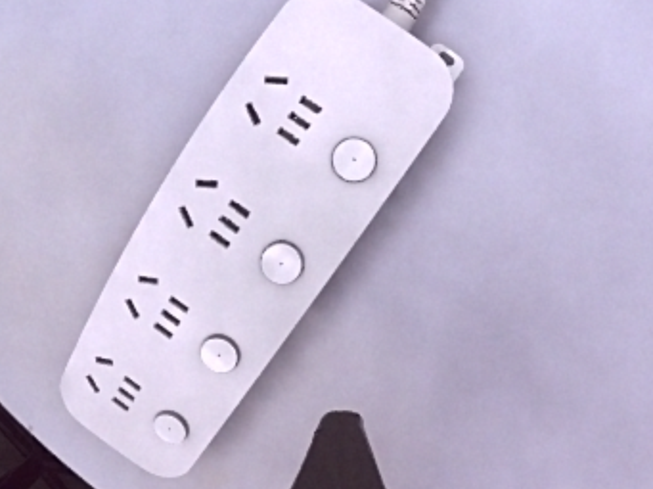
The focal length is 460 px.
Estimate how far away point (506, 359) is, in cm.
19.1
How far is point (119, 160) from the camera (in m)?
0.18
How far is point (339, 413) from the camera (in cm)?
9.0
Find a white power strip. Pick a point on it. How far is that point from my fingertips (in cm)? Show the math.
Where the fingertips would meet: at (341, 429), depth ≈ 9.5 cm
White power strip: at (203, 257), depth ≈ 15.3 cm
Ahead = object depth − fingertip depth = 15.3 − 9.5 = 5.8 cm
Right of the fingertips ≈ -4.9 cm
Down from the fingertips ≈ -3.3 cm
Total distance = √(ahead² + right² + down²) = √(5.8² + (-4.9)² + (-3.3)²) = 8.3 cm
